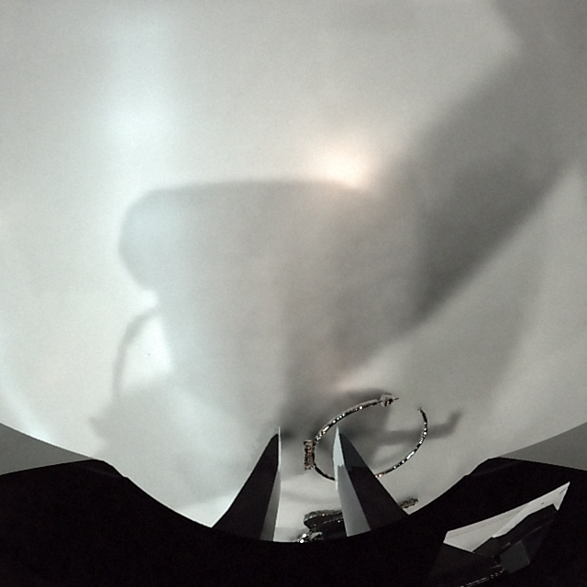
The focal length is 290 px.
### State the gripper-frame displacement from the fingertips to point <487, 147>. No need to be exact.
5 cm to the right, 12 cm up, 1 cm forward.

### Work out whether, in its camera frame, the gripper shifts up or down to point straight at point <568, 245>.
Up.

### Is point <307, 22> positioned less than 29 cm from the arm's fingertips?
Yep.

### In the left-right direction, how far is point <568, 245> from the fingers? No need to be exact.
10 cm to the right.

